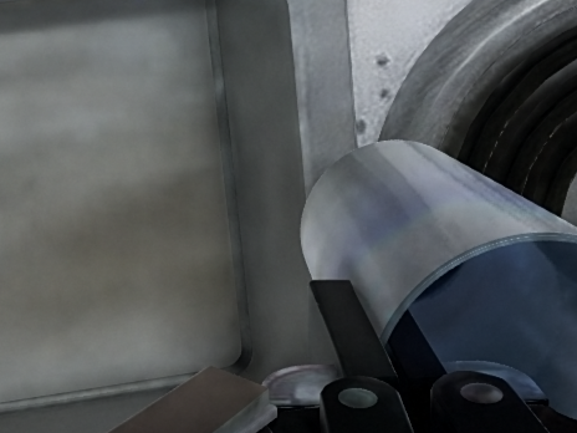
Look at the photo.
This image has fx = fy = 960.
[request] i need the depth for the surface at 111,383
[reply] roughly 335 mm
[request] Where along the depth axis is the surface at 42,179, counting from the camera?
[reply] roughly 306 mm
[request] What depth would a depth sensor at the camera report for the surface at 325,325?
[reply] roughly 150 mm
